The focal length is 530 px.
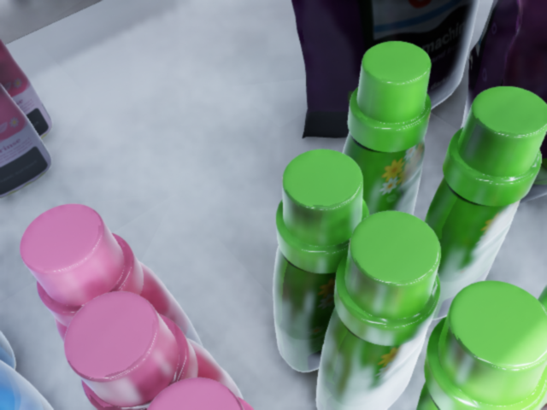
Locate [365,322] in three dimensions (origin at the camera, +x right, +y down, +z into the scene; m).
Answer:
(0.036, 0.046, 0.208)

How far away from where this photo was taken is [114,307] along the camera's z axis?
0.618 feet

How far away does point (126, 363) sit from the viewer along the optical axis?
17.6 cm

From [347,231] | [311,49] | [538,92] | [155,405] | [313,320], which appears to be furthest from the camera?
[311,49]

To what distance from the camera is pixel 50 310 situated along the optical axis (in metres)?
0.222

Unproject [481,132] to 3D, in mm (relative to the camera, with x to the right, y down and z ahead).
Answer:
(91, -32, 233)

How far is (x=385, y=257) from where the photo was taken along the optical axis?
19.3cm

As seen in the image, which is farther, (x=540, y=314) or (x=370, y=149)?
(x=370, y=149)

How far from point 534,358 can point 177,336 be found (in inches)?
5.00

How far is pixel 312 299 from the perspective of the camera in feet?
0.839

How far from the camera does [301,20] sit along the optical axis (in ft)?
1.217

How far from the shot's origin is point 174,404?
16.6 cm

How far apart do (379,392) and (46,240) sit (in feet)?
0.564

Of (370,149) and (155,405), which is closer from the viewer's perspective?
(155,405)

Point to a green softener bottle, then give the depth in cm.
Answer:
(379, 258), 19.3 cm

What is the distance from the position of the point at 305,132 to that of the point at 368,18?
11.8 centimetres

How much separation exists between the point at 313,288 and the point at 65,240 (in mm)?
112

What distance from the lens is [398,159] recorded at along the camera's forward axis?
0.289 meters
